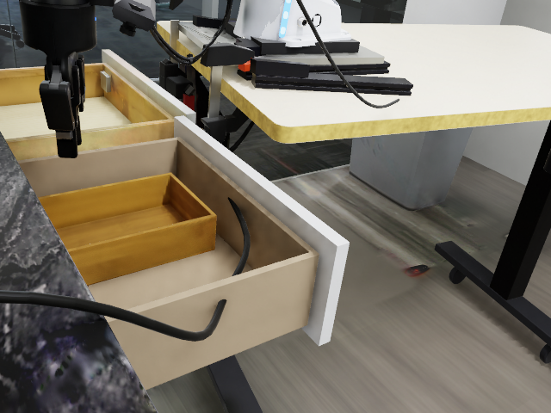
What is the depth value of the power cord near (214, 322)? 0.536 m
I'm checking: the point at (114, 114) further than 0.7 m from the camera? Yep
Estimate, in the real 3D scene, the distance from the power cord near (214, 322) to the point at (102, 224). 0.369 m
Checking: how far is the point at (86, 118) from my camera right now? 1.128 m
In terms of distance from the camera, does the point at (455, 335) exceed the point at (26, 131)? Yep
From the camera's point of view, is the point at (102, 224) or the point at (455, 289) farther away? The point at (455, 289)
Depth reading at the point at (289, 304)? 0.656 m
